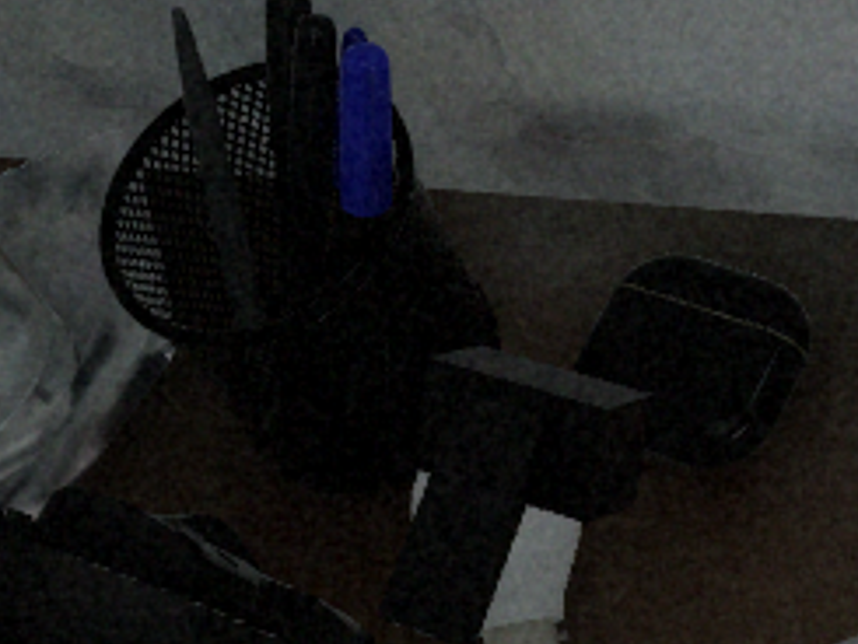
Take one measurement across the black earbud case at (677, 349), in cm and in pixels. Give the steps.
True size ≈ 5.9 cm
Opposite edges: (601, 311), (787, 404)
Size in the image = √((787 − 601)² + (404 − 311)²) = 208 px
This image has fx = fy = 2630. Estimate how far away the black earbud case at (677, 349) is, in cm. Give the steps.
Depth = focal length × true size ÷ size in the image = 2630 × 5.9 ÷ 208 = 74.6 cm
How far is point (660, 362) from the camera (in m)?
0.714
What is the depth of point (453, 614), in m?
0.521
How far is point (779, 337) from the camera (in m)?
0.709
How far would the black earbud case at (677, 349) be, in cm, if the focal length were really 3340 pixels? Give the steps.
Depth = focal length × true size ÷ size in the image = 3340 × 5.9 ÷ 208 = 94.7 cm
